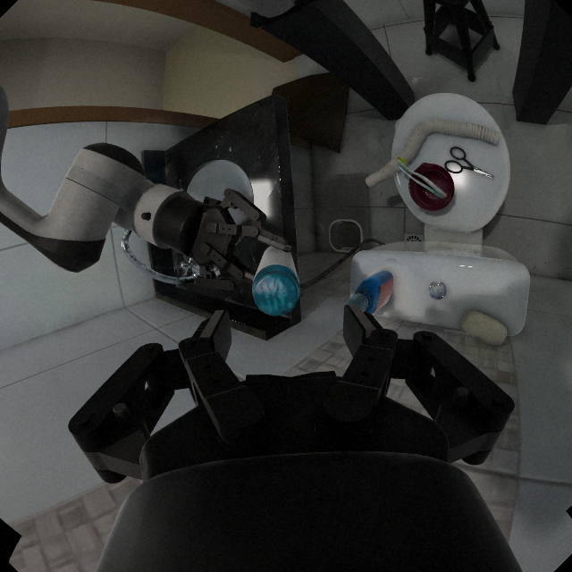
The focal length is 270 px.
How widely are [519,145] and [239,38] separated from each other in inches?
55.91

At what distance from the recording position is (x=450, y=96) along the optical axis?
56.1cm

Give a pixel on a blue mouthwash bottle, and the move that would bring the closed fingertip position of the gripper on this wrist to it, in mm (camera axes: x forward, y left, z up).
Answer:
(382, 279), offset (321, -179, 34)

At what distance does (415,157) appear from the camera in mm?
693

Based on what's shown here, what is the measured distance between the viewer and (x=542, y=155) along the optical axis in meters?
0.654

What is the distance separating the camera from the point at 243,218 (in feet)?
2.449

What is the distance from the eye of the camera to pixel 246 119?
501 mm

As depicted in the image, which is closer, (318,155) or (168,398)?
(168,398)

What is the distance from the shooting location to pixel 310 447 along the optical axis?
0.057 m

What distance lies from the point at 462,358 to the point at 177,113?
0.998 m

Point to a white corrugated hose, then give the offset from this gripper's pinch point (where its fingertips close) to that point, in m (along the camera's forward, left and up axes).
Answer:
(416, 140), offset (0.481, -0.374, 0.440)

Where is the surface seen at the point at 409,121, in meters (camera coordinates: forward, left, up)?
(0.664, -0.382, 0.508)

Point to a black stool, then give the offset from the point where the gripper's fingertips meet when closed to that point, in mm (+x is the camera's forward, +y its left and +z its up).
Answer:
(437, 27), offset (477, -644, 1123)

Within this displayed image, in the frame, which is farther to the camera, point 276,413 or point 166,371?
point 166,371

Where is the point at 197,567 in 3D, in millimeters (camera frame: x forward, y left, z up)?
(14, 8, -26)

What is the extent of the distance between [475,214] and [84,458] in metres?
0.979

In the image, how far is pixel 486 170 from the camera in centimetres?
57.0

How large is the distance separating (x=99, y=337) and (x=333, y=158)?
1.286 meters

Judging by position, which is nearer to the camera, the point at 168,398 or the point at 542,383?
the point at 168,398

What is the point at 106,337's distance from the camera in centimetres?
52.9
